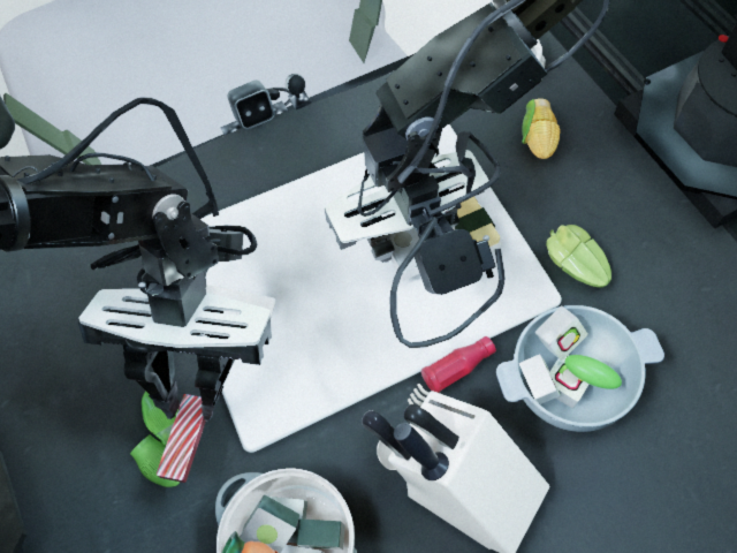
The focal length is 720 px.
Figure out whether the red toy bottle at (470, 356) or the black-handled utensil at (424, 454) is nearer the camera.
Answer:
Closer: the black-handled utensil
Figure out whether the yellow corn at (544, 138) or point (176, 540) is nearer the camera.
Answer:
Closer: point (176, 540)
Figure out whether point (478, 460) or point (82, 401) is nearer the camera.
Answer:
Closer: point (478, 460)
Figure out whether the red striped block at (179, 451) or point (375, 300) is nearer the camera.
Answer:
Closer: the red striped block at (179, 451)
